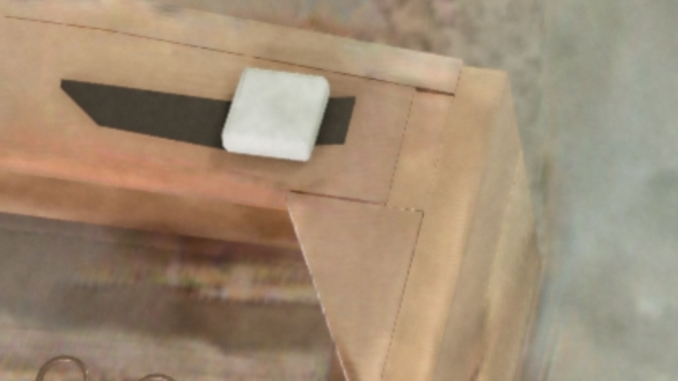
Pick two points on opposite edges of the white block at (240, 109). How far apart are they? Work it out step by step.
True size ≈ 15.6 cm
Endpoints: (60, 87), (350, 123)
Size in pixels = √((350 - 60)² + (123 - 87)²) = 292 px
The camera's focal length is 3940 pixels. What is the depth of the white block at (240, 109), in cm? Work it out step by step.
Distance = focal length · true size / size in pixels = 3940 · 15.6 / 292 = 210.5 cm
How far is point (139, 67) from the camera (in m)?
2.074
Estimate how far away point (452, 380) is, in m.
2.008
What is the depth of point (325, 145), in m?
2.039
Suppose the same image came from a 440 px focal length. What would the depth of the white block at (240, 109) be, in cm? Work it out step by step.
Distance = focal length · true size / size in pixels = 440 · 15.6 / 292 = 23.5 cm
